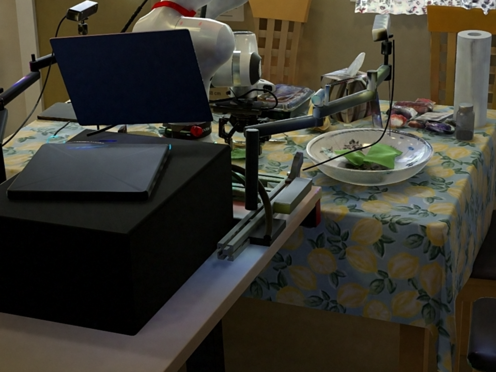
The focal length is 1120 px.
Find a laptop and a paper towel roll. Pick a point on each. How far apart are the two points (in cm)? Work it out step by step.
Laptop: pixel (172, 69), depth ≈ 237.8 cm
Paper towel roll: pixel (477, 63), depth ≈ 326.0 cm
Gap across the image ≈ 83.9 cm
Depth gap = 326.0 - 237.8 = 88.2 cm
Distance = √(gap across the image² + depth gap²) = √(83.9² + 88.2²) = 121.7 cm
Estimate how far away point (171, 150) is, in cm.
242.7
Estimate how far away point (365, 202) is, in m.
2.838
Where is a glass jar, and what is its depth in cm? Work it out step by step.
Location: (468, 128)
Edge pixels: (464, 140), (465, 112)
Apparent size = √((465 - 464)² + (140 - 112)²) = 28 px
True size ≈ 8.5 cm
Distance from the camera = focal length · true size / apparent size = 1120 · 8.5 / 28 = 340.0 cm
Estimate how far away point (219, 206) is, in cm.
242.9
